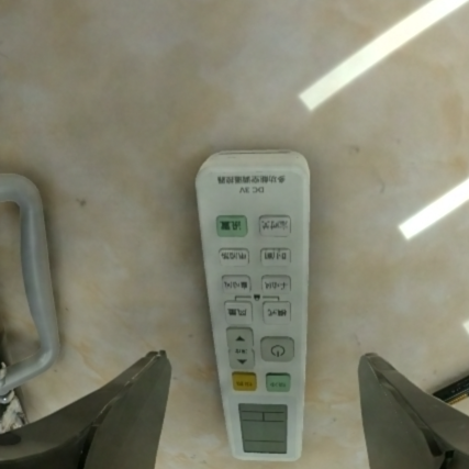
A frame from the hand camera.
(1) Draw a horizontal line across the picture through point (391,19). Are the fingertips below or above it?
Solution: The fingertips appear below point (391,19) in the picture.
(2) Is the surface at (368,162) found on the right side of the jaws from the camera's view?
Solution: yes
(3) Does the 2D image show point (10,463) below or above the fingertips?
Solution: In the 2D image, point (10,463) is below the fingertips.
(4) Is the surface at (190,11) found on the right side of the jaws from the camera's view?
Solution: no
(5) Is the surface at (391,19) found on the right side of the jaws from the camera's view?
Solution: yes
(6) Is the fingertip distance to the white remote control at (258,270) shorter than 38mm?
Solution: yes
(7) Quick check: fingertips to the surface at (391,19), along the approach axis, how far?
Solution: About 63mm, forward only.
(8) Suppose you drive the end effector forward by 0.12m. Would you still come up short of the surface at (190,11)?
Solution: no
